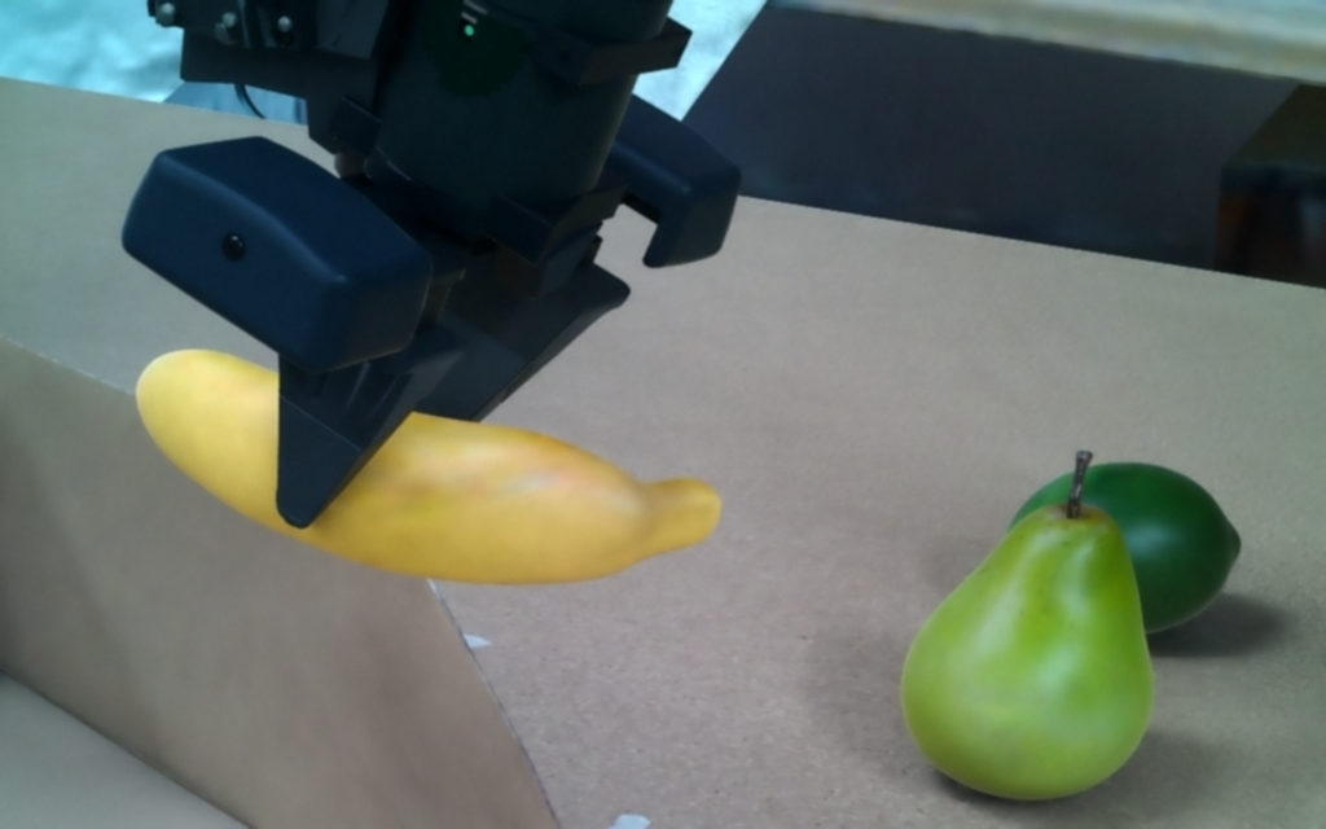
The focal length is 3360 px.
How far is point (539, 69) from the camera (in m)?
0.755
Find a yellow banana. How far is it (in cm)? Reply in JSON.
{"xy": [434, 472], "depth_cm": 80.0}
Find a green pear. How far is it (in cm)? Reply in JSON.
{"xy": [1062, 580], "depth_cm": 100.6}
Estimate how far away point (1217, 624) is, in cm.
115.6
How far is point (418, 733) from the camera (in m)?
0.916
